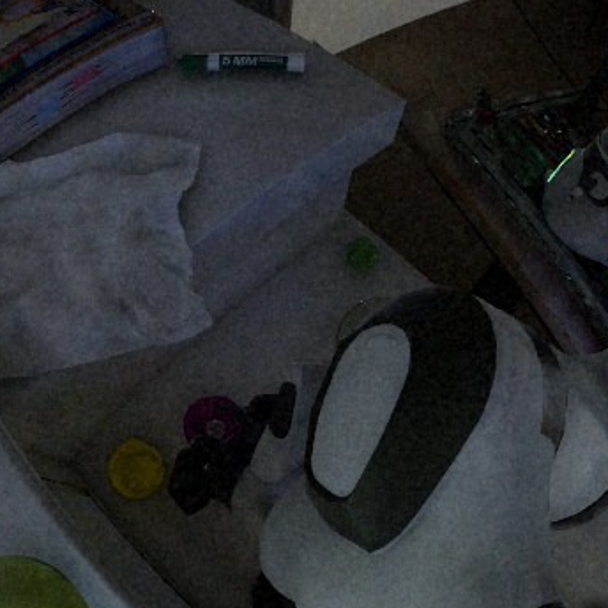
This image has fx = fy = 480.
In this picture, how far from the camera is the green tennis ball at (x=11, y=601), in centimeters? No need to be exact.
13 cm
In this picture, how far from the camera is the point at (x=377, y=488), in centimeters? No need to be exact.
16 cm
In this picture, how far from the camera is the white crumpled paper towel at (x=115, y=234), in centimeters? No need to be exact.
32 cm
In this picture, how far from the camera is the point at (x=108, y=195), in centimeters? No need to be exact.
34 cm
In this picture, how far from the camera is the point at (x=389, y=190), in centimeters? No need to be exact.
176 cm
In this picture, how far from the camera is the point at (x=379, y=379), in centimeters? No need to be exact.
18 cm
Please tell me the depth of the point at (x=303, y=46) as seen from the camera. Use centimeters. No need to be exact.
46 cm
